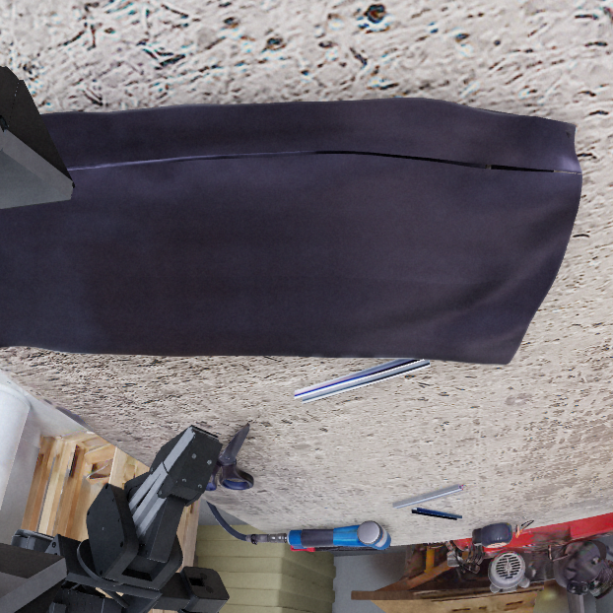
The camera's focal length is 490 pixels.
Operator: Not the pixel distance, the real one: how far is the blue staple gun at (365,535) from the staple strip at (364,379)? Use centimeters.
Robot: 51.1 centimetres
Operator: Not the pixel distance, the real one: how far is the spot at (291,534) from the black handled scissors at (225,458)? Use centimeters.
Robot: 39.9 centimetres
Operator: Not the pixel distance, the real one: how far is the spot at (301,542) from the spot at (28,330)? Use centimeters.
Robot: 68.6 centimetres
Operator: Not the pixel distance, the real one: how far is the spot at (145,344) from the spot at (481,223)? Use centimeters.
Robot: 23.6 centimetres
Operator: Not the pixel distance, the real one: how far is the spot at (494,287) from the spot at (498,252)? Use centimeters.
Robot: 3.3 centimetres
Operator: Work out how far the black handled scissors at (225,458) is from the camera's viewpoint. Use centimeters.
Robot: 54.7 centimetres
